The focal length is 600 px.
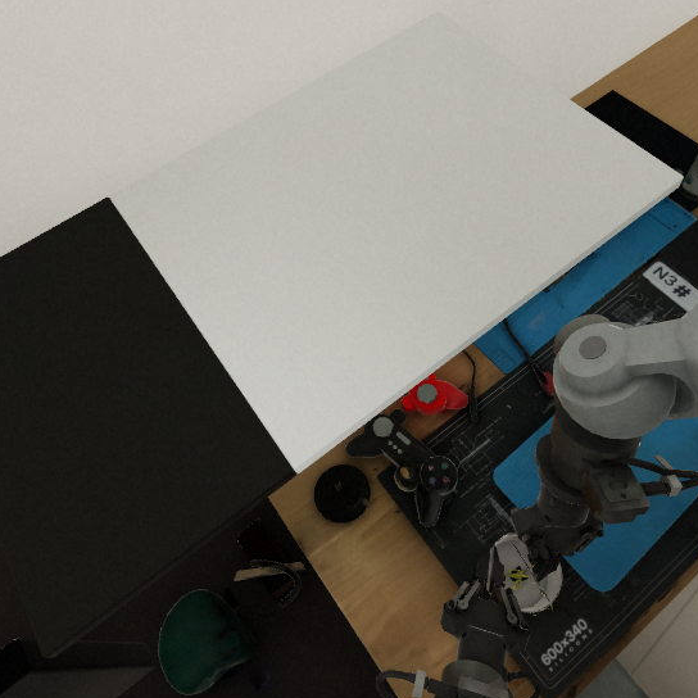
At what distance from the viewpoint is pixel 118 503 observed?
548 millimetres

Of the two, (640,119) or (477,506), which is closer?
(477,506)

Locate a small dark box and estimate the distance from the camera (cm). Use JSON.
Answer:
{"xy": [275, 571], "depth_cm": 86.5}

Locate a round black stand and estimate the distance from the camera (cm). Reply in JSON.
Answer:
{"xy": [338, 501], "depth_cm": 86.2}

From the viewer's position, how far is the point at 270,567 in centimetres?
86.5

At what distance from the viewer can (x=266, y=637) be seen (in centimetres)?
89.3

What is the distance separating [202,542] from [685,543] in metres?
0.631

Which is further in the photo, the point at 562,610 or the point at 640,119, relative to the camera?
the point at 640,119

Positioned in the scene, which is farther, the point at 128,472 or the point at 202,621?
the point at 202,621

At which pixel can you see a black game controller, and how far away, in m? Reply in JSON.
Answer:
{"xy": [409, 458], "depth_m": 0.843}

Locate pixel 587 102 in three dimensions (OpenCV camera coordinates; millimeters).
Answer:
(484, -502, 1156)

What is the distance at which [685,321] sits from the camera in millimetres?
440

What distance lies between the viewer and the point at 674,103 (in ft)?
3.703

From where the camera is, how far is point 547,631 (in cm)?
77.2

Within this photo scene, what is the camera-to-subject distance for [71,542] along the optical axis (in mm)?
538

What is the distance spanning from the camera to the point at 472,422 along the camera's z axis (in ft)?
2.944

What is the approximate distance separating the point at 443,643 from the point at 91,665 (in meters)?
0.410

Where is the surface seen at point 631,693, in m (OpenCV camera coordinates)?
(0.549, 0.662, 1.206)

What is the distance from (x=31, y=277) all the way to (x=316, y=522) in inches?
19.20

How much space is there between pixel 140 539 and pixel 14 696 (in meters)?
0.162
